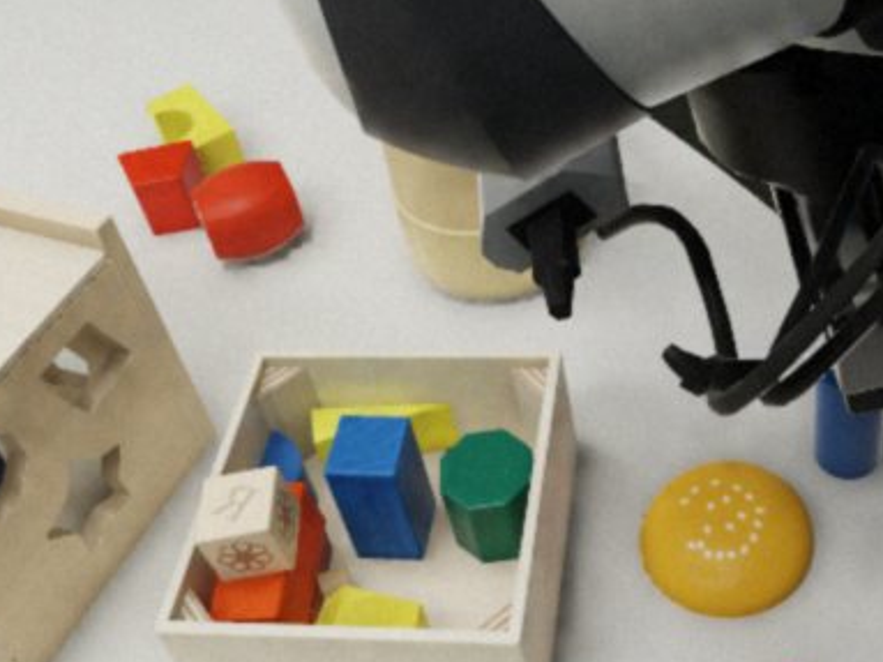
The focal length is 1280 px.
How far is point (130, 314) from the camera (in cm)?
51.9
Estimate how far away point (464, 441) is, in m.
0.521
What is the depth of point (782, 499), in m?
0.520
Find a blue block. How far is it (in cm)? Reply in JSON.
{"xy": [379, 462], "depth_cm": 49.2}
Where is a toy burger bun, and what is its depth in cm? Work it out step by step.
Location: (761, 545)
Edge pixels: (669, 482), (786, 599)
Apparent size = √((786 − 669)² + (599 − 482)²) = 165 px
Physical size ≈ 6.8 cm
Distance = focal length × physical size ÷ apparent size = 1280 × 6.8 ÷ 165 = 52.8 cm
